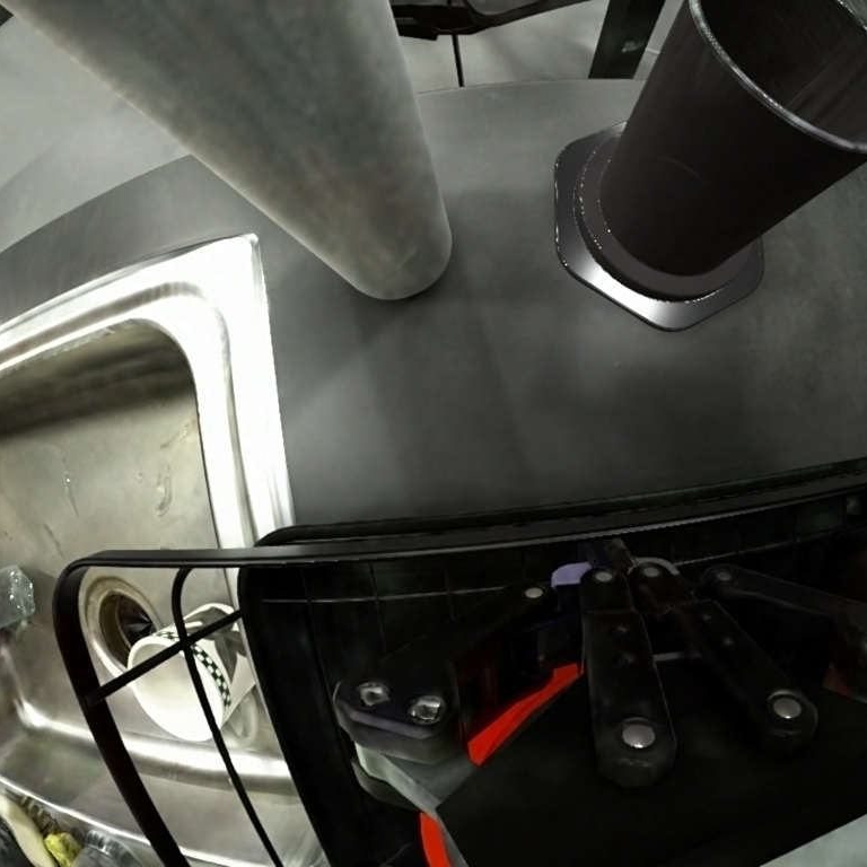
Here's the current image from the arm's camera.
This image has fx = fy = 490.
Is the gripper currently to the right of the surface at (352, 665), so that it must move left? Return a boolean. True
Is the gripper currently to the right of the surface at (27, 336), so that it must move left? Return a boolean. True
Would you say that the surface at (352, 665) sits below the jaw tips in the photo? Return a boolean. True.
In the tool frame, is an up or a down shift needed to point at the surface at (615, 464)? Up.
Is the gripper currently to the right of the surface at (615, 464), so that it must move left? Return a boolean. False
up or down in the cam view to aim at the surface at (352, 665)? Down.
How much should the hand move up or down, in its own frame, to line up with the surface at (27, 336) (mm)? Up 88 mm.
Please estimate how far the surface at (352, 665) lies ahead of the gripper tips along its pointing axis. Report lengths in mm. 14 mm.
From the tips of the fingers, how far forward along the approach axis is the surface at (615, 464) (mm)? 49 mm.
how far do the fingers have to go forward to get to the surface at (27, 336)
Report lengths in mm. 60 mm.
